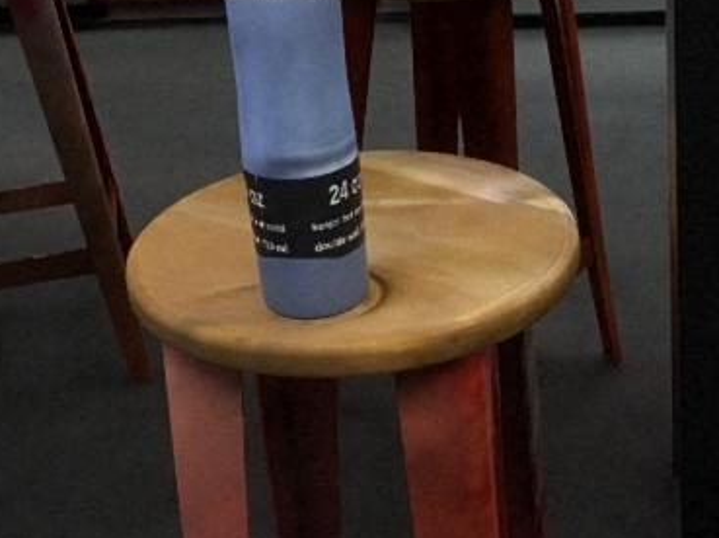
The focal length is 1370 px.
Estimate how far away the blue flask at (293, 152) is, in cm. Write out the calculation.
Actual size ~ 7.3 cm
Edge pixels: (242, 158), (358, 146)
Apparent size = sqrt((358 - 242)**2 + (158 - 146)**2) = 117 px
Distance = focal length * actual size / apparent size = 1370 * 7.3 / 117 = 85.5 cm
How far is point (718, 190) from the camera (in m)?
1.11
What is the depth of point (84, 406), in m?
2.09
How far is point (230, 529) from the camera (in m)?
0.97
